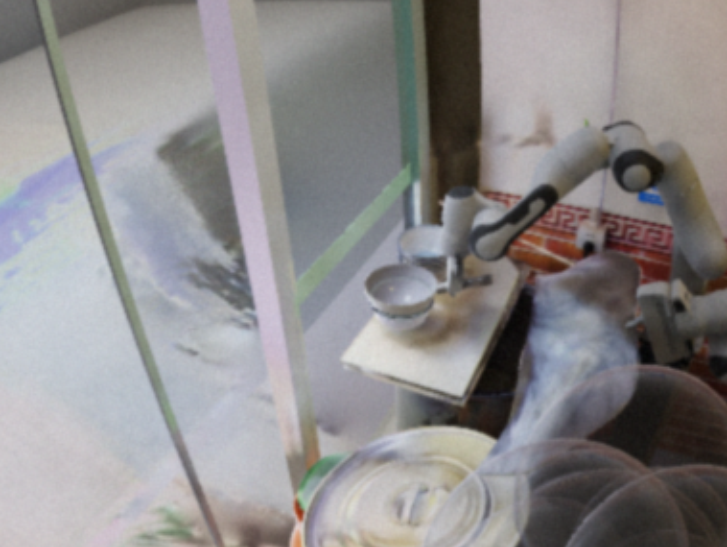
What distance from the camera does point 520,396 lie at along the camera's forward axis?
135.1 centimetres

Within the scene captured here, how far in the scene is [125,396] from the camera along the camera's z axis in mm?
2917

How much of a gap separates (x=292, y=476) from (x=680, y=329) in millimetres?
1152

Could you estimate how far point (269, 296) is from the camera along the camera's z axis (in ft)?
4.44

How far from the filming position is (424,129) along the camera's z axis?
1.95 m

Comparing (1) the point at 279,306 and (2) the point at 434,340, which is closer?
(1) the point at 279,306

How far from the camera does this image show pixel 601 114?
1.69 metres

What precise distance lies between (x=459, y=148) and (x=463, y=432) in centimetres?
93.1

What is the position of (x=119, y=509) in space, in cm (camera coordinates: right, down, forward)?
(-100.2, 102.2, 236.3)

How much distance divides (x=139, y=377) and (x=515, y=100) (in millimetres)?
2292

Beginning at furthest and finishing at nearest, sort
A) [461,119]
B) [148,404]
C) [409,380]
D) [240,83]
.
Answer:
[148,404]
[461,119]
[409,380]
[240,83]

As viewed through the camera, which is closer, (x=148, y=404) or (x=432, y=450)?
(x=432, y=450)

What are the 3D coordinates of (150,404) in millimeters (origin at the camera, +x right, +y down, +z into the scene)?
(-1030, 653, 2875)

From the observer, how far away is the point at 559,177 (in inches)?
54.51

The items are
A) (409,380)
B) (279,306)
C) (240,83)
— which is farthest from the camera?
(409,380)

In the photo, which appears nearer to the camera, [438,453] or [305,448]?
[438,453]

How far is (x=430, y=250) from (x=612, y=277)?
2.066ft

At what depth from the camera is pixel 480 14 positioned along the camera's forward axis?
169.1 centimetres

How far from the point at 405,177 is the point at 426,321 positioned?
47.6 centimetres

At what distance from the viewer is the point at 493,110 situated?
185.1 centimetres

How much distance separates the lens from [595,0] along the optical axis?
59.62 inches

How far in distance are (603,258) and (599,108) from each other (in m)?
0.44

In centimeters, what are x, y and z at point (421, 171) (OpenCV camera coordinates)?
(19.0, -32.8, 199.7)
